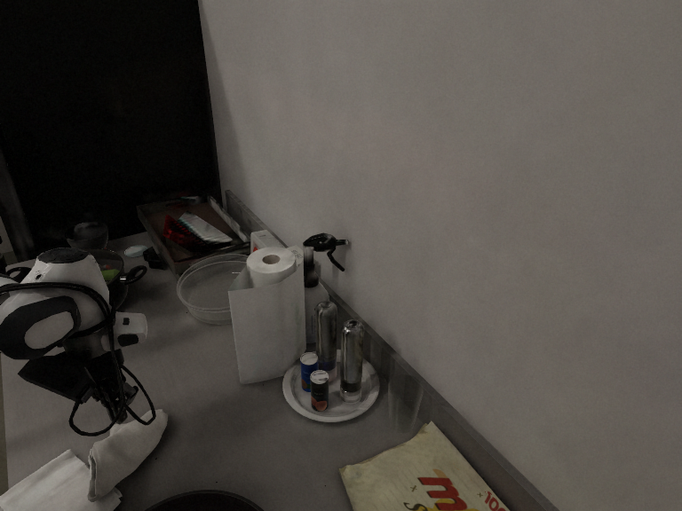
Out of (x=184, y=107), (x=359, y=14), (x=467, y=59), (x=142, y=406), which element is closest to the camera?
(x=467, y=59)

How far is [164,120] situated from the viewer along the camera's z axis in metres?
1.73

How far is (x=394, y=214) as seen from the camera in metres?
0.99

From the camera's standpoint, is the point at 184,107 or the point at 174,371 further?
the point at 184,107

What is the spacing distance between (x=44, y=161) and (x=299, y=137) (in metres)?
0.91

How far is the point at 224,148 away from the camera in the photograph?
5.944 feet

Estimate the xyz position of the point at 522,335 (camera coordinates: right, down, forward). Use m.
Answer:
(0.290, 0.128, 0.784)

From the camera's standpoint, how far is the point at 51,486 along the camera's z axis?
93.1 centimetres

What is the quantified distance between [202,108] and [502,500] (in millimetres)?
1547

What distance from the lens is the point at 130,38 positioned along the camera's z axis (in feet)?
5.13

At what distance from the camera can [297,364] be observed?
1.22 meters

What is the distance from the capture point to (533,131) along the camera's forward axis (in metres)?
0.66

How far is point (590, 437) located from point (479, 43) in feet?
1.96

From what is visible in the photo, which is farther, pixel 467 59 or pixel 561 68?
pixel 467 59

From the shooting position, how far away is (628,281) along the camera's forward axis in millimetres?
606

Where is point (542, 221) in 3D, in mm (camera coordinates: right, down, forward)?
(283, -48, 691)

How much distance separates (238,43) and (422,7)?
0.82m
